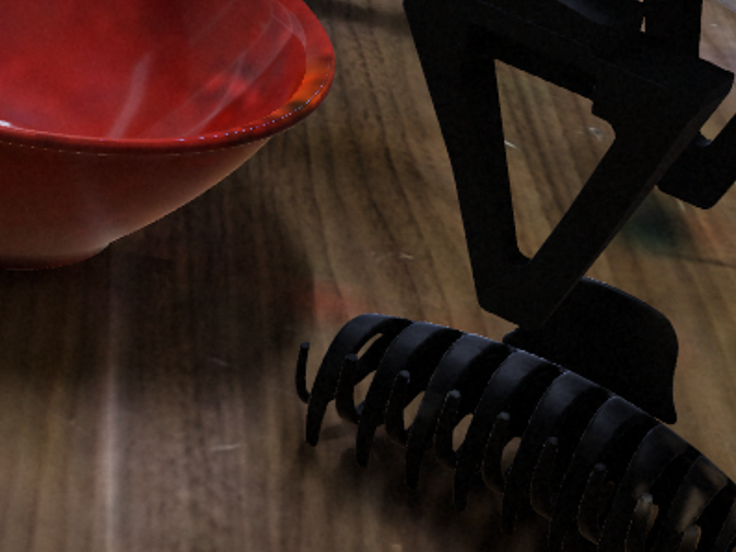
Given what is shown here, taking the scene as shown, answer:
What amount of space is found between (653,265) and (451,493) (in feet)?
0.526

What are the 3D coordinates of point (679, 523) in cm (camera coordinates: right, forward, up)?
(6.9, 74.5, -5.5)

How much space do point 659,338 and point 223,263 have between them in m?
0.135

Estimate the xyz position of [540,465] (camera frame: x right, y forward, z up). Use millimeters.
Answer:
(39, 753, -43)

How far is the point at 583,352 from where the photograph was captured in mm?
787

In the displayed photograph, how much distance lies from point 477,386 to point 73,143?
113mm

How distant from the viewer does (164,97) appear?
2.893 feet

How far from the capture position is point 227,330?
0.829 meters

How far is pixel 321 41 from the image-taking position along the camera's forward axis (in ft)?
2.796

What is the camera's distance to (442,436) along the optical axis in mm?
764

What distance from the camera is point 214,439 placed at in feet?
2.558

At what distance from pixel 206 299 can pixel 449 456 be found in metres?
0.100

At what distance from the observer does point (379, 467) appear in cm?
78.7

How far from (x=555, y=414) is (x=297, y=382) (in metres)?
0.061

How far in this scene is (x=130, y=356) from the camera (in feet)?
2.644

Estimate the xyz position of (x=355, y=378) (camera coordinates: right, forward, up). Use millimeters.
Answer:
(-3, 798, -24)

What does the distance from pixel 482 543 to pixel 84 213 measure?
0.125 m

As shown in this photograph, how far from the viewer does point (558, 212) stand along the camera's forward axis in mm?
939
